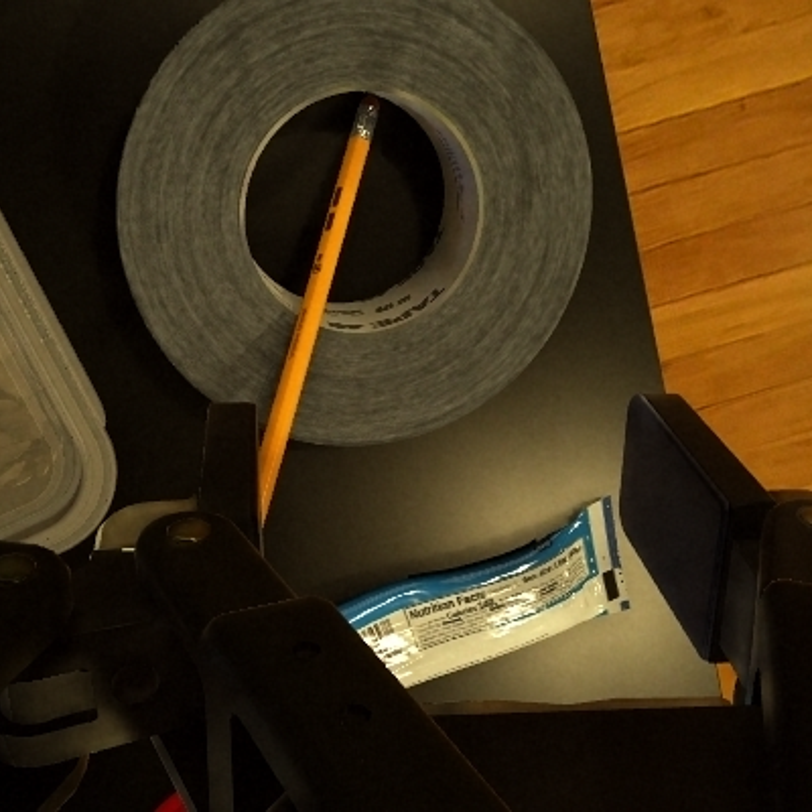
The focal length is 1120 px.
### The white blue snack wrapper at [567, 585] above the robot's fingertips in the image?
No.

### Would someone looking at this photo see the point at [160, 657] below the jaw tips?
Yes.

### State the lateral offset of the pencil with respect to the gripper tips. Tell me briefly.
Just about 0.7 in to the left.

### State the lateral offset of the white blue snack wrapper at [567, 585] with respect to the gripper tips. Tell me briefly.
Just about 3.6 in to the right.

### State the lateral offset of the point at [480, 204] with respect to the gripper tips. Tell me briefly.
Just about 1.7 in to the right.

